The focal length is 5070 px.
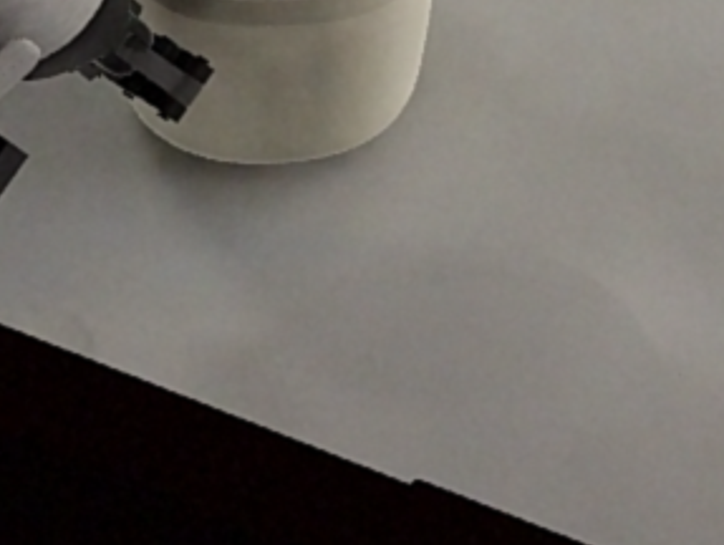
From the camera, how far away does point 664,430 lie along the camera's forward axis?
1988 millimetres

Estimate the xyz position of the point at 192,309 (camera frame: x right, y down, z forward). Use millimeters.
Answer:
(-67, 14, 2009)

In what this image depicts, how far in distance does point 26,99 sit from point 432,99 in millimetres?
165

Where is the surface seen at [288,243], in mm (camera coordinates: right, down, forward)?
(-29, -12, 2026)

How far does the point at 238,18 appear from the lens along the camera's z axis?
1.934 m

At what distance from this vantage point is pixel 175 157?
80.51 inches

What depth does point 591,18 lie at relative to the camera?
2.087 metres

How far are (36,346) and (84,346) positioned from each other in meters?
1.156

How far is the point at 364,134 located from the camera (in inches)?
79.93

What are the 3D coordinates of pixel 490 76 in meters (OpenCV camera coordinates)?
(0.053, -0.080, 2.071)

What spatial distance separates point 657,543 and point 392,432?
11.3 centimetres

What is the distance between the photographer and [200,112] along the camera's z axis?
1998mm

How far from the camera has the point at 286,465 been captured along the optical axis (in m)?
0.834

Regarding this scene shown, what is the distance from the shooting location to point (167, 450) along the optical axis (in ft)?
2.738

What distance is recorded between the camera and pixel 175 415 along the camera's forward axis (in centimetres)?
83.8
